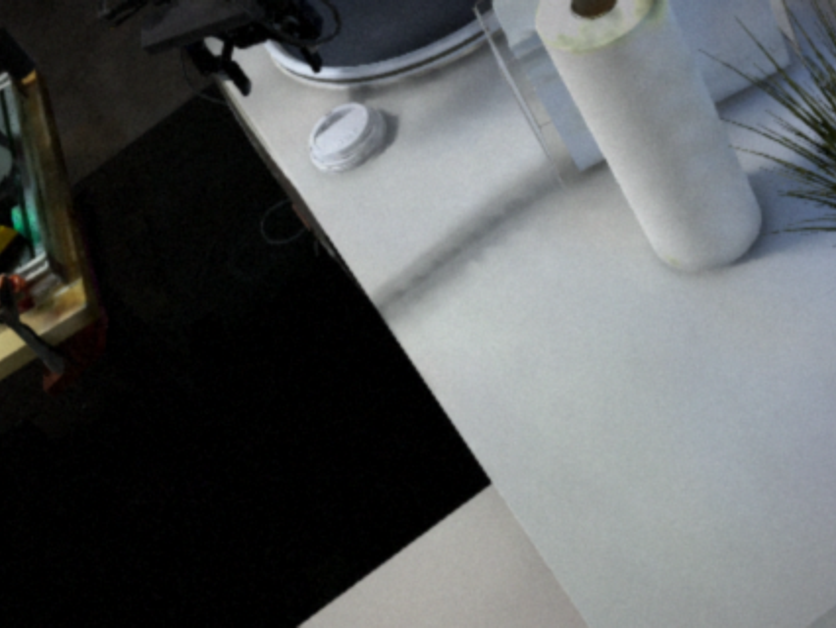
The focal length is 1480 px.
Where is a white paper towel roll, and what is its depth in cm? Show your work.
Pixel: (668, 116)
Endpoints: (600, 150), (708, 92)
Apparent span = √((708 - 600)² + (150 - 92)²) = 123 px
Physical span ≈ 10.0 cm
Depth = focal length × physical span / apparent span = 1480 × 10.0 / 123 = 120.3 cm
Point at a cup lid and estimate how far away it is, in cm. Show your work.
Pixel: (332, 152)
Endpoints: (315, 164), (371, 108)
Apparent span = √((371 - 315)² + (164 - 108)²) = 79 px
Physical span ≈ 8.9 cm
Depth = focal length × physical span / apparent span = 1480 × 8.9 / 79 = 166.7 cm
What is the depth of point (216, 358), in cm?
263.4
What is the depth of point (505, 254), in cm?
144.0
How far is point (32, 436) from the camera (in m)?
2.558
